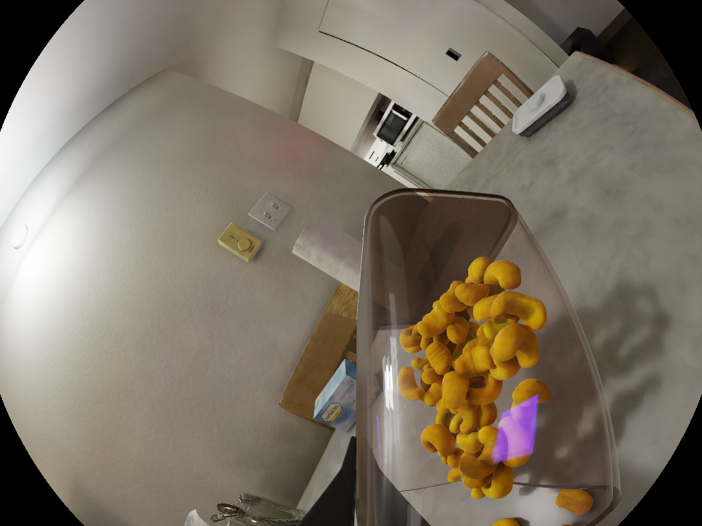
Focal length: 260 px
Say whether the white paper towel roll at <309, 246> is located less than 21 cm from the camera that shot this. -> no
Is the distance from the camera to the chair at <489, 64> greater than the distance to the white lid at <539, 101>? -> yes
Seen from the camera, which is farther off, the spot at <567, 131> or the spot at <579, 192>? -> the spot at <567, 131>
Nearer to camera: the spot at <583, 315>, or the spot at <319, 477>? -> the spot at <583, 315>
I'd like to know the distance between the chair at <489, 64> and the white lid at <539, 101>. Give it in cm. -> 53.3 cm
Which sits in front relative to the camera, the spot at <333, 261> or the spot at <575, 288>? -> the spot at <575, 288>
